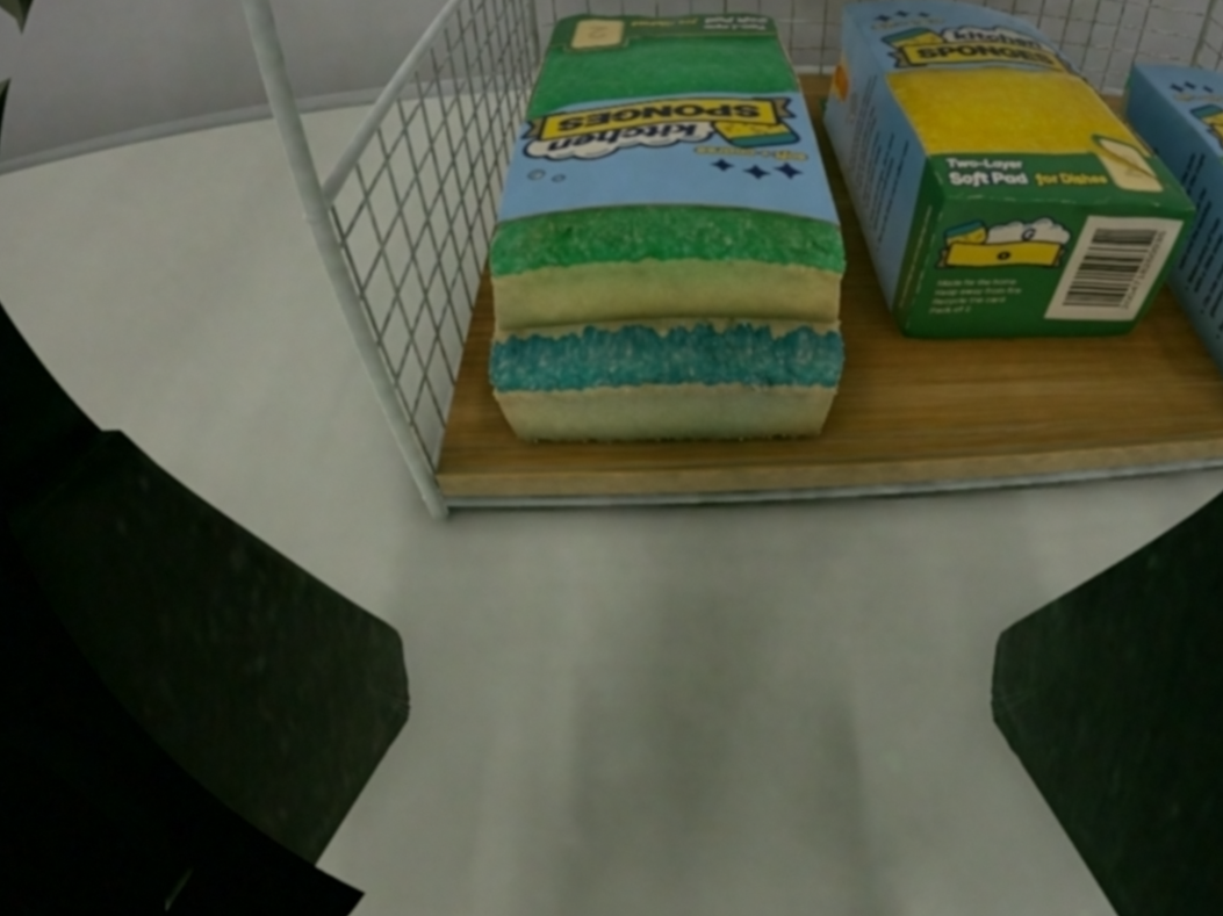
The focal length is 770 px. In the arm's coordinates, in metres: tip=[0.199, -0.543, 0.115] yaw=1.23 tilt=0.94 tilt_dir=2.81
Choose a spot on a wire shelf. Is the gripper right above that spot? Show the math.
Wire shelf: at (943, 404)
Going straight down, the gripper lands at: (698, 739)
Offset right in the picture ≈ 0.057 m
Offset up in the picture ≈ 0.071 m
Picture right, in the arm's axes = (cos(yaw), sin(yaw)) = (cos(1.23), sin(1.23)) = (0.334, 0.942)
Picture up, in the arm's axes = (-sin(yaw), cos(yaw)) = (-0.942, 0.334)
Move = offset right * picture right + offset up * picture up = 0.057 * (0.334, 0.942) + 0.071 * (-0.942, 0.334) = (-0.048, 0.077) m
Goal = tip + move = (0.199, -0.543) + (-0.048, 0.077) = (0.151, -0.466) m
Length of the move = sqrt((-0.048)^2 + 0.077^2) = 0.091 m
Lined up (within 0.02 m)? 0.091 >= 0.02, so no
